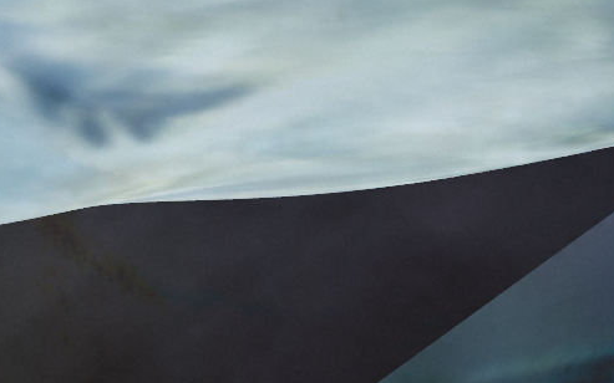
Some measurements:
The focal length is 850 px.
Input: what is distance of the point at (436,225) to the camera
Tell me briefly.
Output: Roughly 152 millimetres from the viewpoint.
Input: What depth would a depth sensor at the camera report for the point at (176,355)? Tell me briefly.
Output: It's about 154 millimetres away.
Input: how far is the point at (125,350) from the point at (176,355) in real life
Tell me briefly.
Output: Straight line: 9 millimetres.
Input: Less than 210 millimetres between the lens and the point at (506,148)?
Output: Yes
